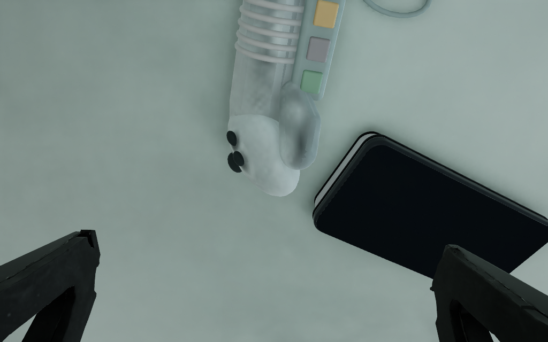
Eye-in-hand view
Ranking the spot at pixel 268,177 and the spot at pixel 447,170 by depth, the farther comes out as the spot at pixel 447,170.
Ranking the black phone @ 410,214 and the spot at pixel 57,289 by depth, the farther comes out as the black phone @ 410,214.
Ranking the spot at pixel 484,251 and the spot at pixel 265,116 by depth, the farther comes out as the spot at pixel 484,251.
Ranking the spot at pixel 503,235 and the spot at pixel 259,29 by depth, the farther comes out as the spot at pixel 503,235.
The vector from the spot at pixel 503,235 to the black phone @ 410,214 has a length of 6.8 cm.
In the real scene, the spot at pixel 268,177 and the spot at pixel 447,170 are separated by 11.9 cm, point to point.
